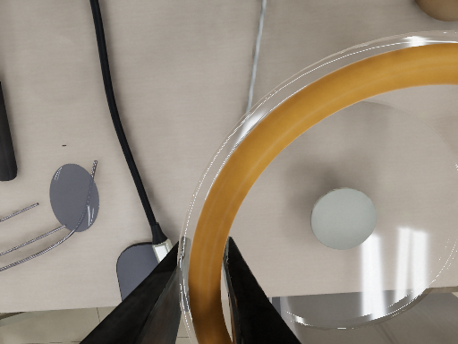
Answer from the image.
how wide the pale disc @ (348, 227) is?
0.037 meters
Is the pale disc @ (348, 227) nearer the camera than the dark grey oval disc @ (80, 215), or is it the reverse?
the pale disc
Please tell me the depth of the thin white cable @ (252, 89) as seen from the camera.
0.143 meters
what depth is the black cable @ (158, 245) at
0.156 meters
